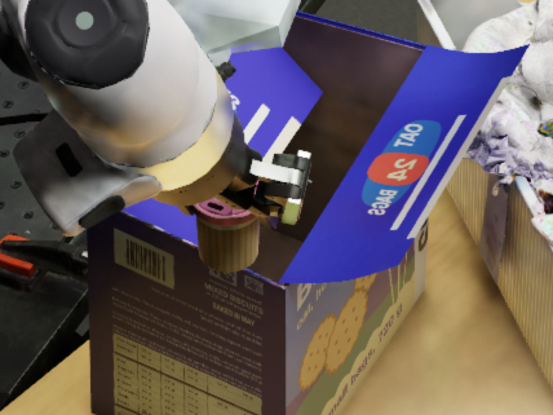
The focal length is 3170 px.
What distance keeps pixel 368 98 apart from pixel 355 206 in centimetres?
18.7

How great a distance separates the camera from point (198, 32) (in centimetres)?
188.5

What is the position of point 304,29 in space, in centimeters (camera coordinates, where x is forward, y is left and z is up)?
(231.2, -2.0, 13.0)

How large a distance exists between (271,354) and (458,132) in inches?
7.84

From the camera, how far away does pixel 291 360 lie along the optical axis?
2.190 metres

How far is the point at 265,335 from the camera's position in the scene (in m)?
2.170

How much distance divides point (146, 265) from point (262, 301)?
9.6cm

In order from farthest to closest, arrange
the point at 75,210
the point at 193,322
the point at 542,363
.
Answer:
the point at 542,363, the point at 193,322, the point at 75,210

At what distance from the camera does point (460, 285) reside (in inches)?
95.99

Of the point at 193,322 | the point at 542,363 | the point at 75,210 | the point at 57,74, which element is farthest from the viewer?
the point at 542,363

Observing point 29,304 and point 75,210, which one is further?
point 29,304

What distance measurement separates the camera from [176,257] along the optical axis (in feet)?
7.107

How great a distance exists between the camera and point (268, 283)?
212.8 cm

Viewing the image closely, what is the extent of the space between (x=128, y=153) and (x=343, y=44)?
1.721ft

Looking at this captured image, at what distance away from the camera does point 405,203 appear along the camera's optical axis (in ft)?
7.014

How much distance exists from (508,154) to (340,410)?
230 mm

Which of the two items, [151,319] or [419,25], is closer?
[151,319]

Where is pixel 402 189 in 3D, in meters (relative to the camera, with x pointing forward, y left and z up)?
(2.155, -0.086, 0.012)

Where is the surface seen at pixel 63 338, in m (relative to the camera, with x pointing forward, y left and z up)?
(2.418, 0.162, -0.100)

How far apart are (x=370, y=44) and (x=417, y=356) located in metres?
0.250

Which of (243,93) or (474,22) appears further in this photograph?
(474,22)

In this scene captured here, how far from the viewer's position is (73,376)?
93.26 inches

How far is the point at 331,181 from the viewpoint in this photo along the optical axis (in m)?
2.401
